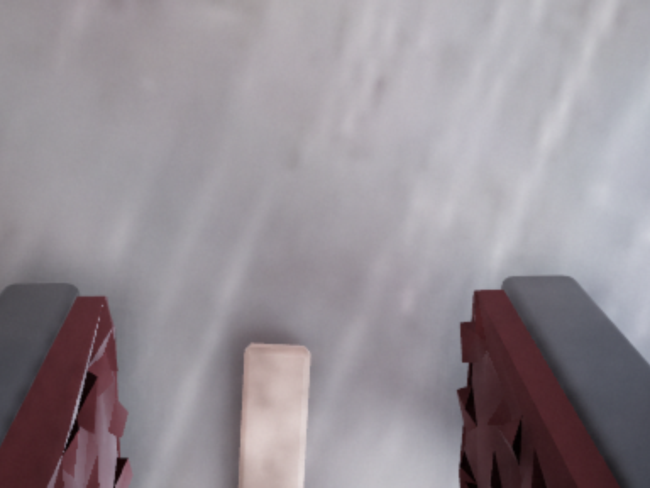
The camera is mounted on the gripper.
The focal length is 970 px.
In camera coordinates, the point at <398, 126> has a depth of 0.076 m.
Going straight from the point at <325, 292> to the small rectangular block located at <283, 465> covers 0.014 m.
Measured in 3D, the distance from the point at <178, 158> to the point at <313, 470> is 0.027 m.
